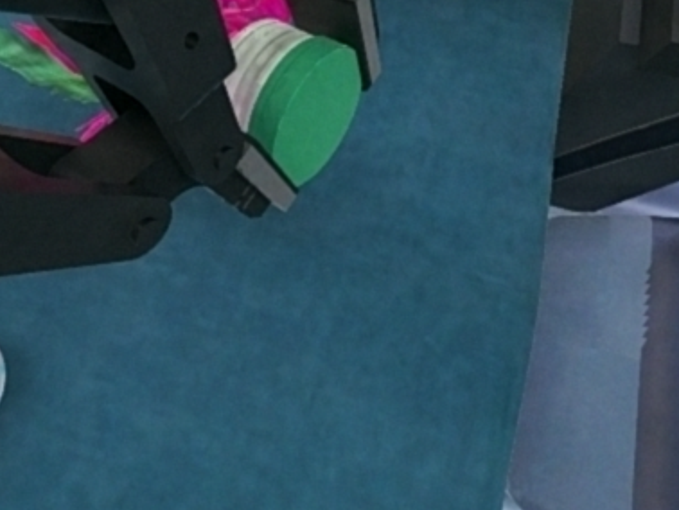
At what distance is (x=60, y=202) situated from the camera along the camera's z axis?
5.8 centimetres

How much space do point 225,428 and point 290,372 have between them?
0.036 meters

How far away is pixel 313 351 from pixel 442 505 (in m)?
0.079

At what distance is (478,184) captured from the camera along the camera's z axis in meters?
0.231

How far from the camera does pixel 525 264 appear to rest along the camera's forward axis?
8.99 inches

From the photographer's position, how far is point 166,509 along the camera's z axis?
223 millimetres

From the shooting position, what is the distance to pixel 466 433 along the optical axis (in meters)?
0.224

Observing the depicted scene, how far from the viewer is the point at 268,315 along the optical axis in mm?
228

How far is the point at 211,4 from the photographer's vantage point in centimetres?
5.3

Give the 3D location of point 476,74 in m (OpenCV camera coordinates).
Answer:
(0.073, -0.101, 0.236)

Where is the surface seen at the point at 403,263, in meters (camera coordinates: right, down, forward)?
(0.029, -0.001, 0.229)

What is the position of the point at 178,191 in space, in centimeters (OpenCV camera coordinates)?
(-3.1, -1.4, 8.6)

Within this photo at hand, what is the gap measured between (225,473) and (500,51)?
0.803 ft

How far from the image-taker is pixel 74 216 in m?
0.062

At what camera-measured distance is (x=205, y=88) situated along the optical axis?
62 mm
